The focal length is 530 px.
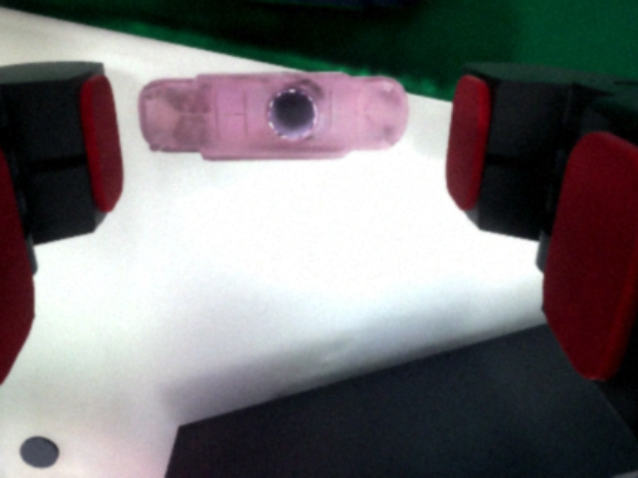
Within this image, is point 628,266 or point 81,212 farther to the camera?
point 81,212

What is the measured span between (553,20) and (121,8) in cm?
14.6

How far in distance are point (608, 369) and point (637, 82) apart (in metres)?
0.065

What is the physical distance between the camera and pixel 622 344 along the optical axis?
0.236ft

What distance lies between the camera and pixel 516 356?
0.198 m

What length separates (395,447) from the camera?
6.83 inches

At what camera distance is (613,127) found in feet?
0.258

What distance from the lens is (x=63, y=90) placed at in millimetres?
118

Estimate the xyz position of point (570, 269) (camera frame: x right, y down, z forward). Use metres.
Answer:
(0.040, 0.005, 0.086)

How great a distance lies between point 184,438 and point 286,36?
0.516 ft

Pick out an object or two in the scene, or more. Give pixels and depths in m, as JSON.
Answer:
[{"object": "dark grey disc", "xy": [32, 447], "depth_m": 0.224}]

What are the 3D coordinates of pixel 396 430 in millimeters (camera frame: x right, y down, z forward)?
(26, 65, 180)

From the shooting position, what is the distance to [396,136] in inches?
7.19

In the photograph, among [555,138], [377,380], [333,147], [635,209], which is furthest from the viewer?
[377,380]

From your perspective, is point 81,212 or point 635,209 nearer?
point 635,209

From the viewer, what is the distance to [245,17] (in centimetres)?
17.7

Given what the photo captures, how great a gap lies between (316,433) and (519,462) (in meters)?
0.069

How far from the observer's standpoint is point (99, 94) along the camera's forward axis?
0.132m
